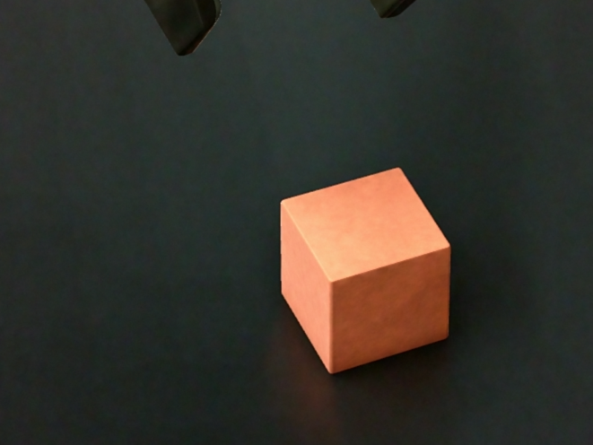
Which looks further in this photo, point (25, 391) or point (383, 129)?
point (383, 129)

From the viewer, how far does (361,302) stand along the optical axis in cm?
97.1

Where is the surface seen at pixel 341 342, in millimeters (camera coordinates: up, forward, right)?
(-32, 978, 12)

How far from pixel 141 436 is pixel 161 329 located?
4.0 centimetres

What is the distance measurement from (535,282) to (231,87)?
0.12 metres

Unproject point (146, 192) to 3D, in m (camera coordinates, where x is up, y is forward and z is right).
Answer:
(0.009, 1.039, -0.042)

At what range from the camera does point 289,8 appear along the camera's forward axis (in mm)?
1098

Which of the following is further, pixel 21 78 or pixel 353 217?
pixel 21 78

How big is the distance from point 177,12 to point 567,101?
15.7 cm

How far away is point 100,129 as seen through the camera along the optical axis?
1059mm

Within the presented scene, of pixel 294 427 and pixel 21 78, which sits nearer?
pixel 294 427

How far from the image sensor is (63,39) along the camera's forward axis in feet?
3.57

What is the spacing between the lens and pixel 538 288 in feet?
3.31

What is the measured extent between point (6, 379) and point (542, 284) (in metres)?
0.15

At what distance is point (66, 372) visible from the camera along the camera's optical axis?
98.7 cm

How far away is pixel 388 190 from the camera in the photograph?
987 millimetres

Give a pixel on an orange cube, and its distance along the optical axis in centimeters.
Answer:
(336, 265), 96.6 centimeters

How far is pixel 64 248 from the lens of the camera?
102.3 cm
